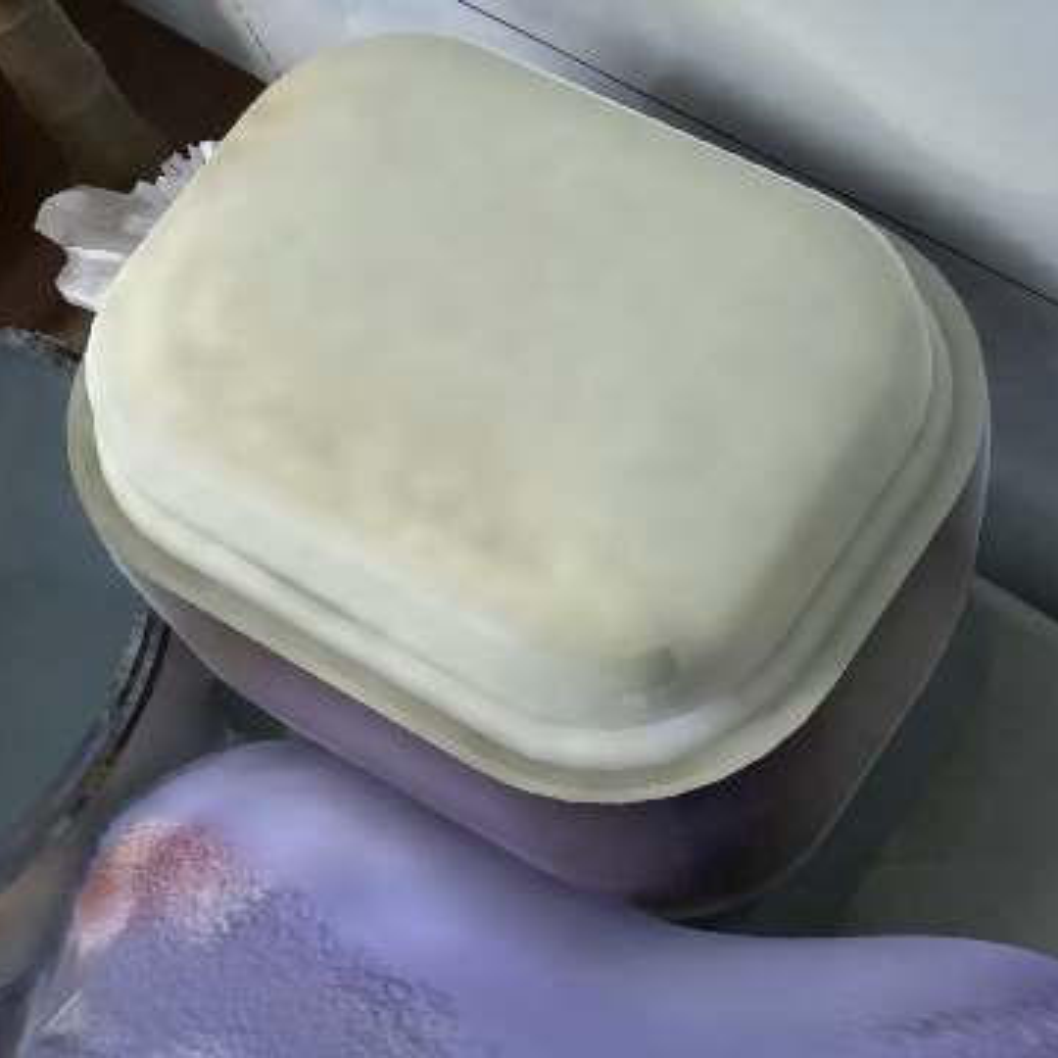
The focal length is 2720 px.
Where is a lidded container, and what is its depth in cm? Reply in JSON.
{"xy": [542, 612], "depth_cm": 81.8}
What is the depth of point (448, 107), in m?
0.909
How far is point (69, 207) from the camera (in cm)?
125.8
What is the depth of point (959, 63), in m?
0.819
